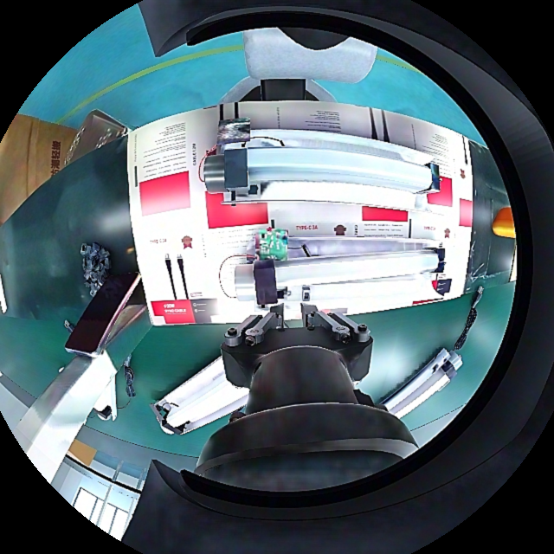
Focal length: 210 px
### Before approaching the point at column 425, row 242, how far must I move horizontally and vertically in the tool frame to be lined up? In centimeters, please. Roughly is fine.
In the gripper frame, pointing the fingers straight at the point at column 425, row 242 calls for a shift of 24 cm to the right and 8 cm up.

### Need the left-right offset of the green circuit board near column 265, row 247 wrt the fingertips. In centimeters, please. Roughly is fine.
My estimate is 3 cm to the left.

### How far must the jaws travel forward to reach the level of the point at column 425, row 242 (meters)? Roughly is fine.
Around 0.09 m forward.

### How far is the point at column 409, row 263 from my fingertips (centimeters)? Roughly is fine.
approx 18 cm

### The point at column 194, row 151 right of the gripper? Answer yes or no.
No

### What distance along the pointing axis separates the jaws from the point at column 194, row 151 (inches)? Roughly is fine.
Estimated 2 in.

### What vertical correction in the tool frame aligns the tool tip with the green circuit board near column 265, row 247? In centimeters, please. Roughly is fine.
Go 6 cm up.

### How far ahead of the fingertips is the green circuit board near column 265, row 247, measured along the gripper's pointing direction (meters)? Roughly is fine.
0.04 m or so.

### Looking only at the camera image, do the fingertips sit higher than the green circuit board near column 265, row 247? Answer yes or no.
No.

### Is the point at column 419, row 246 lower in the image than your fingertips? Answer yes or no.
No.

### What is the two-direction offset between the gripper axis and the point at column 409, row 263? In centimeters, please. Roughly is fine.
It's 17 cm to the right and 5 cm up.

